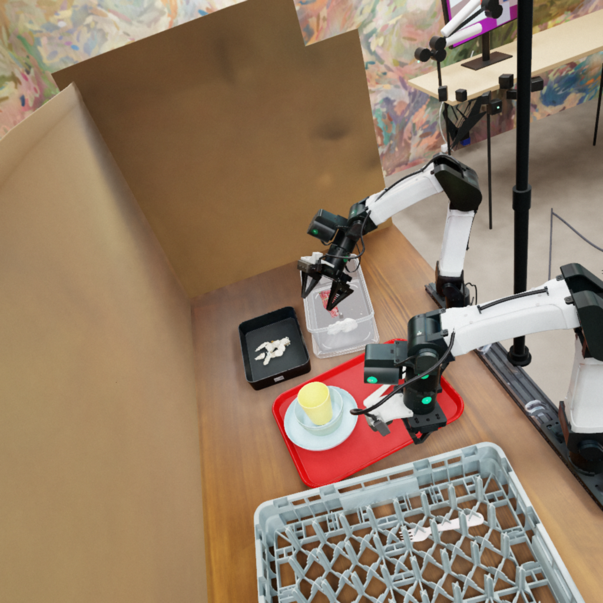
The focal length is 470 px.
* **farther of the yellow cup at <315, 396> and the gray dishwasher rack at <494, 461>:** the yellow cup
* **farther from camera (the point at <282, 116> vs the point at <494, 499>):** the point at <282, 116>
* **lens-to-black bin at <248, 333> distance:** 1.50m
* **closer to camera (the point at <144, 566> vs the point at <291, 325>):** the point at <144, 566>
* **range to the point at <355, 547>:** 0.93m
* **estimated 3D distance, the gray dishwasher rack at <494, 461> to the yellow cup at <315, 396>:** 0.42m
